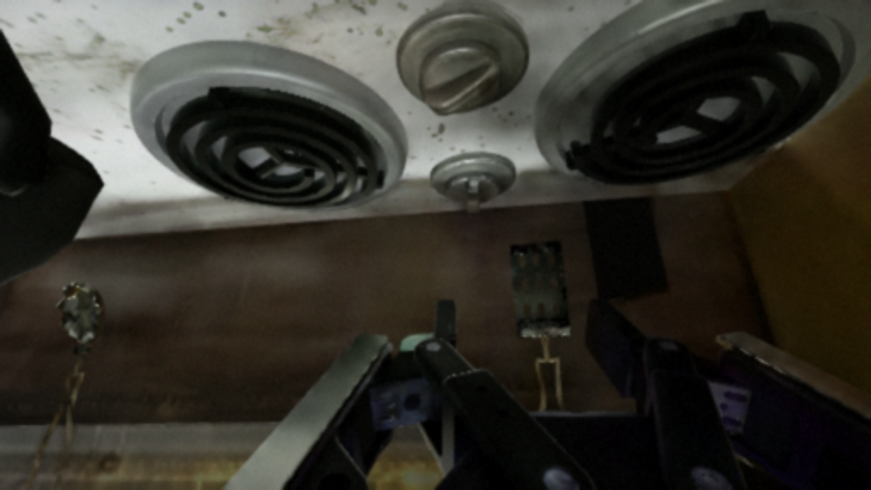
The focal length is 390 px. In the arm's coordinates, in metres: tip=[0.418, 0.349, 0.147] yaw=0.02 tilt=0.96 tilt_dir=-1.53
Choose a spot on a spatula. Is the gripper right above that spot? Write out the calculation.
Spatula: at (531, 271)
Going straight down, the gripper lands at: (501, 122)
Offset right in the picture: about 0.016 m
Offset up in the picture: about -0.037 m
Picture right, in the arm's axes = (cos(yaw), sin(yaw)) = (cos(0.02), sin(0.02)) = (1.000, 0.020)
Picture up, in the arm's axes = (-sin(yaw), cos(yaw)) = (-0.020, 1.000)
Move = offset right * picture right + offset up * picture up = 0.016 * (1.000, 0.020) + (-0.037) * (-0.020, 1.000) = (0.017, -0.037) m
Target = tip + move = (0.418, 0.349) + (0.017, -0.037) = (0.435, 0.312) m
Length of the move = sqrt(0.017^2 + (-0.037)^2) = 0.041 m
Lined up (within 0.02 m)? 0.041 >= 0.02, so no
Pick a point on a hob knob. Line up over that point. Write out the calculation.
Hob knob: at (482, 182)
Going straight down, the gripper lands at: (501, 122)
Offset right in the picture: about -0.006 m
Offset up in the picture: about -0.043 m
Picture right, in the arm's axes = (cos(yaw), sin(yaw)) = (cos(0.02), sin(0.02)) = (1.000, 0.020)
Picture up, in the arm's axes = (-sin(yaw), cos(yaw)) = (-0.020, 1.000)
Move = offset right * picture right + offset up * picture up = -0.006 * (1.000, 0.020) + (-0.043) * (-0.020, 1.000) = (-0.005, -0.043) m
Target = tip + move = (0.418, 0.349) + (-0.005, -0.043) = (0.413, 0.306) m
Length of the move = sqrt((-0.005)^2 + (-0.043)^2) = 0.043 m
Lined up before moving (within 0.02 m)? 0.043 >= 0.02, so no
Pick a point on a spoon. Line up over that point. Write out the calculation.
Spoon: at (84, 327)
Going straight down, the gripper lands at: (501, 122)
Offset right in the picture: about -0.267 m
Offset up in the picture: about -0.090 m
Picture right, in the arm's axes = (cos(yaw), sin(yaw)) = (cos(0.02), sin(0.02)) = (1.000, 0.020)
Picture up, in the arm's axes = (-sin(yaw), cos(yaw)) = (-0.020, 1.000)
Move = offset right * picture right + offset up * picture up = -0.267 * (1.000, 0.020) + (-0.090) * (-0.020, 1.000) = (-0.265, -0.095) m
Target = tip + move = (0.418, 0.349) + (-0.265, -0.095) = (0.153, 0.254) m
Length of the move = sqrt((-0.265)^2 + (-0.095)^2) = 0.282 m
Lined up before moving (within 0.02 m)? 0.282 >= 0.02, so no
